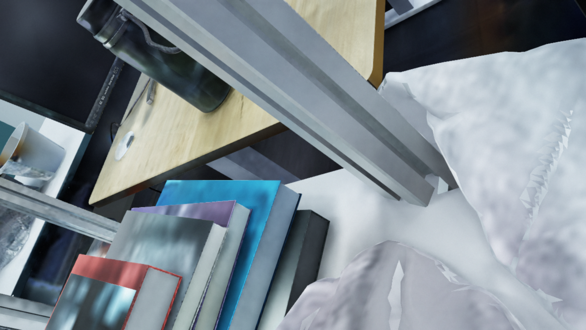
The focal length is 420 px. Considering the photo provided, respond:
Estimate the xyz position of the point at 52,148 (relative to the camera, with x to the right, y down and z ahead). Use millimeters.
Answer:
(-743, -52, 1289)

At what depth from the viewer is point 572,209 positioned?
0.268 meters

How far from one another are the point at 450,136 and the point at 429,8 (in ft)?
4.929

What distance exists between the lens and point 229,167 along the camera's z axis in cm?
77.2

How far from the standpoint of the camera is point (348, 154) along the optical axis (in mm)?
348

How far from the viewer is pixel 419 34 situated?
1.637 metres

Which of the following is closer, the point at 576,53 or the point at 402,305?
the point at 576,53

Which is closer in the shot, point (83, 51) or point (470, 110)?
point (470, 110)

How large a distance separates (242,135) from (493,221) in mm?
372

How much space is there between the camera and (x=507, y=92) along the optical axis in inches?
12.30

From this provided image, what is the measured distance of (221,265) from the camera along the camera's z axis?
1.408ft

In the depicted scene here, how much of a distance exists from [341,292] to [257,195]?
15.6 centimetres

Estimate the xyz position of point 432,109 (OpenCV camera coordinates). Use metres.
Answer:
(0.123, -0.049, 0.368)

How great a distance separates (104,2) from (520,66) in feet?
1.703

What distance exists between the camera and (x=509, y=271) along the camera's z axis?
12.32 inches

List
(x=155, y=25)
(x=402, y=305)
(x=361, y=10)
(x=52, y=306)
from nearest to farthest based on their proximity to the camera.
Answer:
(x=155, y=25), (x=402, y=305), (x=361, y=10), (x=52, y=306)

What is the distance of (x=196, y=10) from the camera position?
0.240 meters
